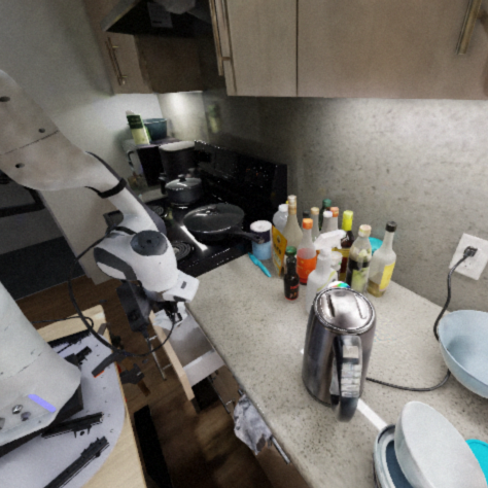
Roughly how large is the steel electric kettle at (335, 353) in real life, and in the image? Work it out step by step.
True span ≈ 26.0 cm
Opposite edges: (326, 402), (349, 286)
Span in the image = sqrt((349 - 326)^2 + (402 - 286)^2) = 118 px
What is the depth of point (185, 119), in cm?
173.7
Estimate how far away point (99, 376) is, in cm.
69.3
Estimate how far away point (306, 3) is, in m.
0.457
